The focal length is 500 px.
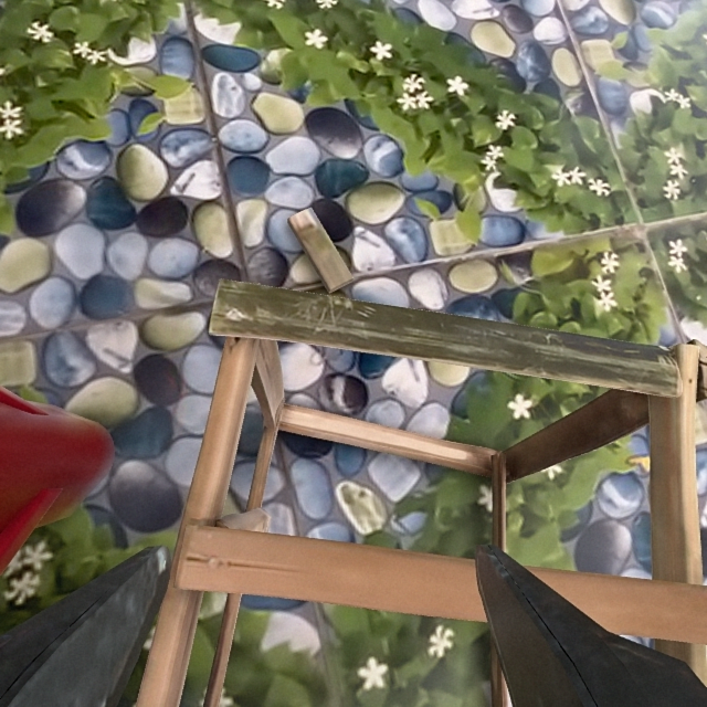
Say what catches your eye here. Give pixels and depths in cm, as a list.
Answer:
- small wooden scrap (314,244): 45.5 cm

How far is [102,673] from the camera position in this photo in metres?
0.062

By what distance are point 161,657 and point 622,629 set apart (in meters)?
0.158

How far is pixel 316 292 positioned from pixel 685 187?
1.375 feet

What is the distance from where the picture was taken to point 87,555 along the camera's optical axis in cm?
38.8

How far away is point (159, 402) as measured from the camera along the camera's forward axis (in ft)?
1.375

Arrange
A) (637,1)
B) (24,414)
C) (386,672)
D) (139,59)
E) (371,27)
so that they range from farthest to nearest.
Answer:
(637,1) > (371,27) > (139,59) > (386,672) > (24,414)

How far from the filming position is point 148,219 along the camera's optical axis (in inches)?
17.77

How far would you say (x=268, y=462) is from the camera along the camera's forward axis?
39.9 cm

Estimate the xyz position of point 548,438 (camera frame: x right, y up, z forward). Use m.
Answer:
(0.142, -0.061, 0.366)

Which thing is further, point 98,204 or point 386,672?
point 98,204

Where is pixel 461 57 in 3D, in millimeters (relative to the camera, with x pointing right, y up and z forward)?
(115, 315, 538)

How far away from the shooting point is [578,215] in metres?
0.516

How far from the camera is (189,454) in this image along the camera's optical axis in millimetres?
414

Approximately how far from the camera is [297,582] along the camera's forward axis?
0.565 ft

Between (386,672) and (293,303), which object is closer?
(293,303)

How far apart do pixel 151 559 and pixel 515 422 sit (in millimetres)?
423

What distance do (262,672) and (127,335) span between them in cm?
29.0
